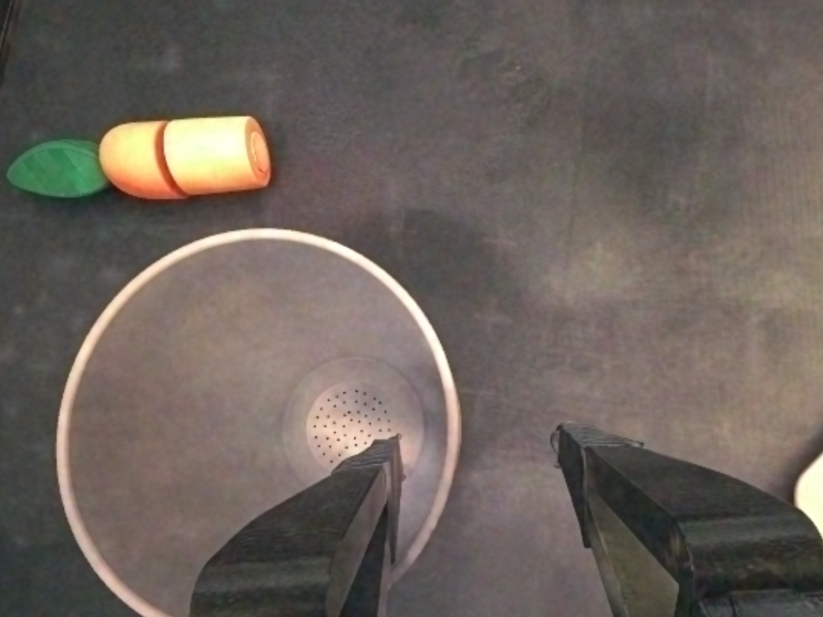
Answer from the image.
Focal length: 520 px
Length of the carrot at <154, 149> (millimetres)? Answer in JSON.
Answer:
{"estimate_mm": 134}
